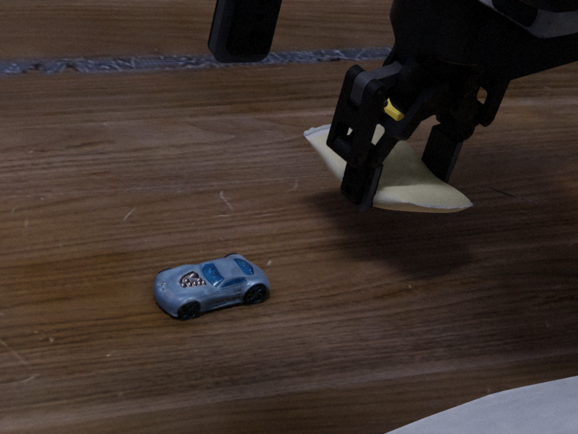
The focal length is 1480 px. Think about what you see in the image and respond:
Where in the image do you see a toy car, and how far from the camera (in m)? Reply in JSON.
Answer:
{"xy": [193, 298], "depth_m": 0.885}

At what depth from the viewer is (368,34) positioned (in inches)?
49.04

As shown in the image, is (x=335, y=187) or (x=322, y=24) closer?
(x=335, y=187)

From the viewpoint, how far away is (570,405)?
0.26 meters

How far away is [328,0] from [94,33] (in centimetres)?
23.4

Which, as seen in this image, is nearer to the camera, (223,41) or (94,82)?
(223,41)

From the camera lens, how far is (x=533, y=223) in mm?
1063

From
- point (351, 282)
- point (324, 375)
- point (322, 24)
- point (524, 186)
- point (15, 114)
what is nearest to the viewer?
point (324, 375)

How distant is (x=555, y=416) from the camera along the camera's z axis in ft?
0.86

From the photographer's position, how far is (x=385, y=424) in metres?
0.85

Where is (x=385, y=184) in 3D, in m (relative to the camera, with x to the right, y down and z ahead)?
(0.061, -0.020, 0.939)

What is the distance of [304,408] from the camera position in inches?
33.42

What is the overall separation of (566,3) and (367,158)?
224 mm

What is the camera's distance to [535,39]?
0.81m

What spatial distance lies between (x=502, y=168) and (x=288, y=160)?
17.1cm

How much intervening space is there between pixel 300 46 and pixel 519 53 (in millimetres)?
410

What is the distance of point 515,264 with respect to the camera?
101.5 cm

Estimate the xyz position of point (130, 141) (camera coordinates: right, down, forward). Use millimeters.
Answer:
(-111, -52, 1034)
